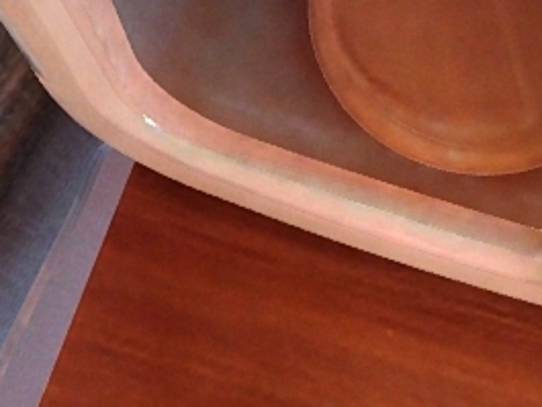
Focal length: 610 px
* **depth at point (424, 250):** 15.2 cm
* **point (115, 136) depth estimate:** 15.5 cm
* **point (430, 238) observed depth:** 14.7 cm
